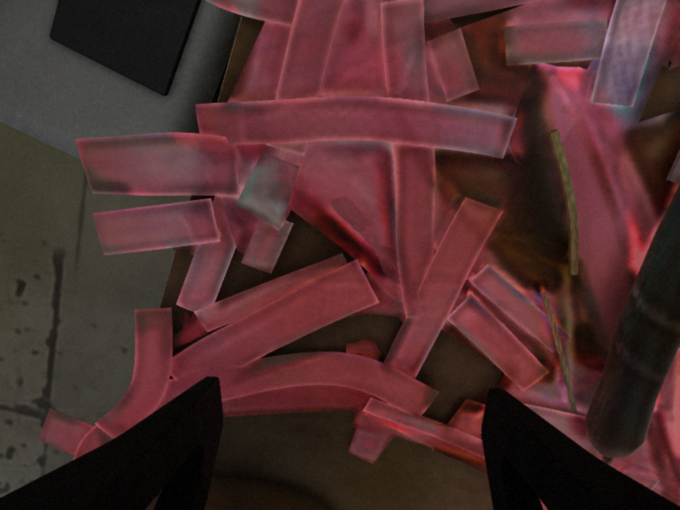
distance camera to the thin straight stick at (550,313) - 0.17 m
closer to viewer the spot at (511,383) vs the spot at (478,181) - the spot at (478,181)
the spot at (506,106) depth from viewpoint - 0.15 m
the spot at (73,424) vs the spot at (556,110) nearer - the spot at (556,110)
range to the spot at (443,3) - 0.14 m
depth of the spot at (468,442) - 0.20 m
